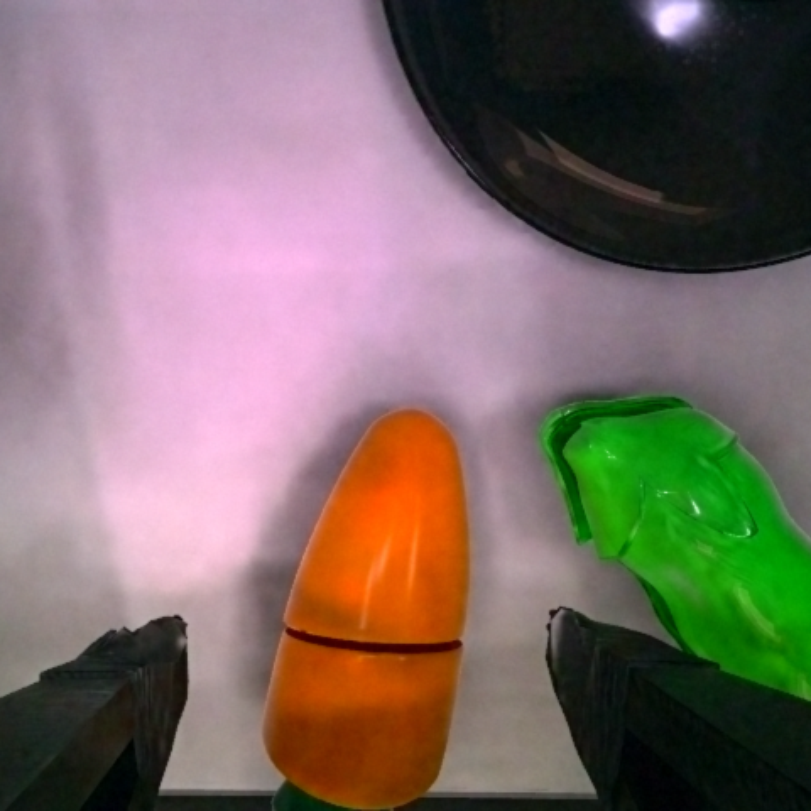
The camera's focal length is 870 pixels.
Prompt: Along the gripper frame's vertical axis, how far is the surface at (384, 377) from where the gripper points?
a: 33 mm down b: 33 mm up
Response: b

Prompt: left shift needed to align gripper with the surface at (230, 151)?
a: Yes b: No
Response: a

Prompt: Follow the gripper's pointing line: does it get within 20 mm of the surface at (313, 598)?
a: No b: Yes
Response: b

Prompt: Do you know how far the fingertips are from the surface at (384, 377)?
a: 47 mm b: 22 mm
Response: a

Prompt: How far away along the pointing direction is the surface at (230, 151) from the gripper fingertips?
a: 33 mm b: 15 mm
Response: a

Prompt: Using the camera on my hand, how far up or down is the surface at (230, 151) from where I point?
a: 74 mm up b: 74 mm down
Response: a

